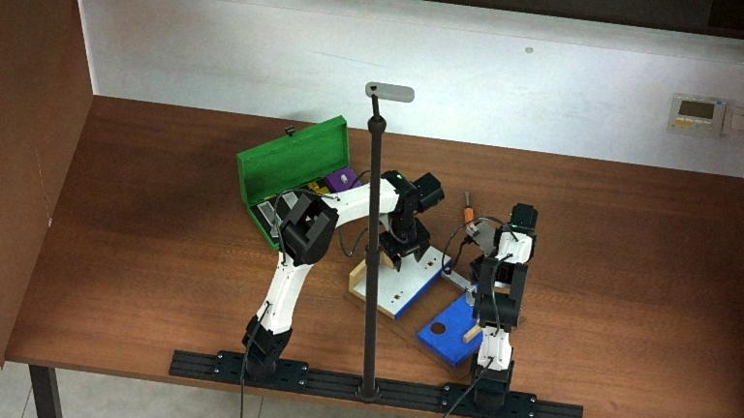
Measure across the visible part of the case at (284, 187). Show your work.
Real size: about 27.7 cm
Edges: (247, 207), (348, 153)
Apparent size = sqrt((348 - 247)^2 + (207 - 153)^2) = 115 px
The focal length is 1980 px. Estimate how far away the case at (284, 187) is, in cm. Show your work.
Distance from the camera = focal length * real size / apparent size = 1980 * 27.7 / 115 = 476.9 cm
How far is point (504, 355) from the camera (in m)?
4.054
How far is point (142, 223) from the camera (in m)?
4.554
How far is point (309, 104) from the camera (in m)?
4.736
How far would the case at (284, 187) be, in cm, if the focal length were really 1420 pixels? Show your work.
Distance from the camera = focal length * real size / apparent size = 1420 * 27.7 / 115 = 342.0 cm
